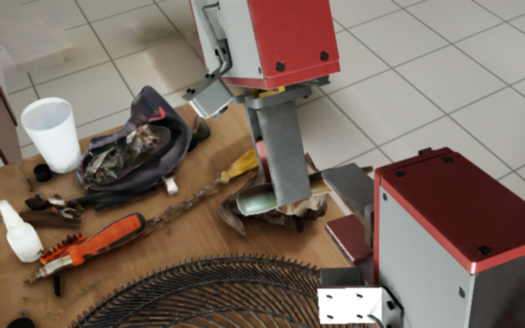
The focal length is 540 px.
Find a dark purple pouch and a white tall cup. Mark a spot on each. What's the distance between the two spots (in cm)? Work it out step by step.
Dark purple pouch: at (152, 172), depth ≈ 87.9 cm
White tall cup: at (53, 116), depth ≈ 91.9 cm
Difference across the image ≈ 19.9 cm
Depth difference = 91.9 − 87.9 = 4.0 cm
Straight-line distance = √(difference across the image² + depth difference²) = √(19.9² + 4.0²) = 20.3 cm
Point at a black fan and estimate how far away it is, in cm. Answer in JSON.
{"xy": [170, 289], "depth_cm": 67.7}
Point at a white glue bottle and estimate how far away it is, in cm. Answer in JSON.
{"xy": [29, 239], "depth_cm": 77.9}
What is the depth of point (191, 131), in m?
0.955
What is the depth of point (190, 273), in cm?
69.9
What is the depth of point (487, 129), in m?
2.133
